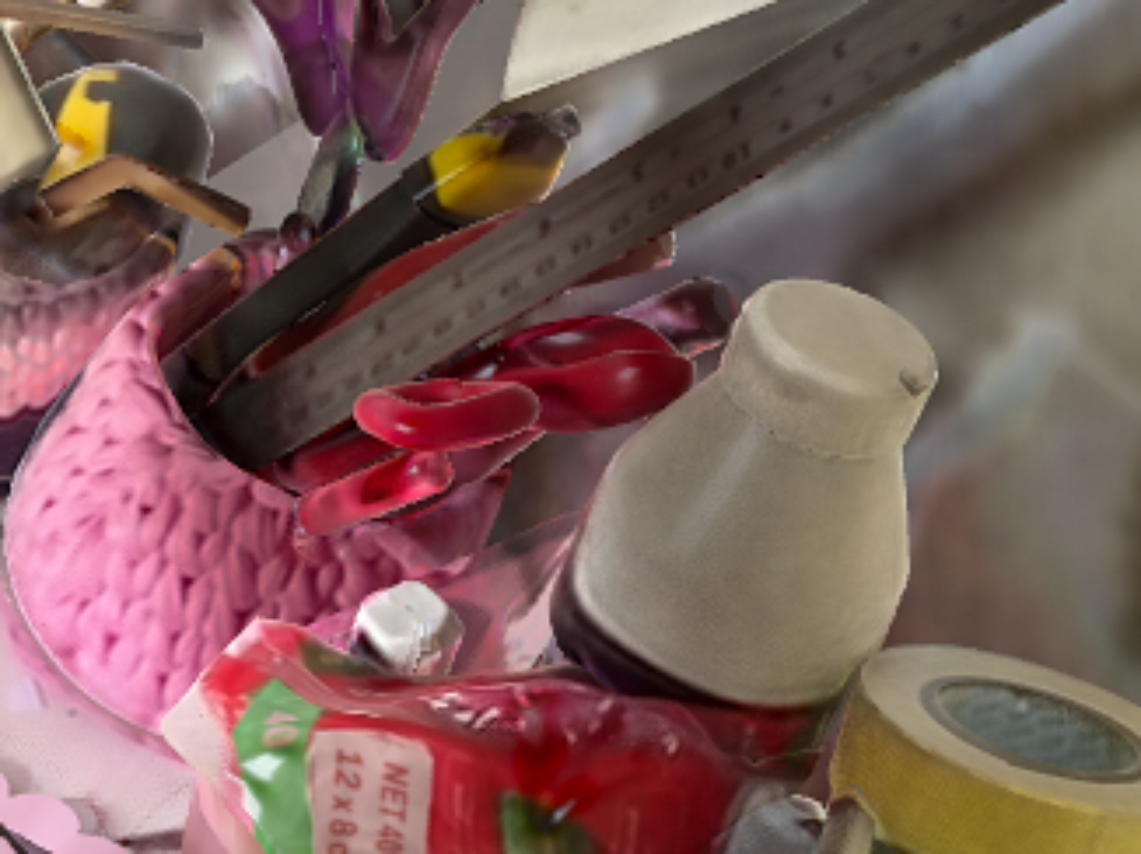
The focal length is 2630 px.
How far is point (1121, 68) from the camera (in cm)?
53.3
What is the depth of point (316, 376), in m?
0.61
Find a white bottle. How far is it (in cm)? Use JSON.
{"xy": [687, 551], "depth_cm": 51.2}
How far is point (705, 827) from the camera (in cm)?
53.3
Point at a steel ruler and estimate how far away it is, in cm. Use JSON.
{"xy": [470, 285], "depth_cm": 58.0}
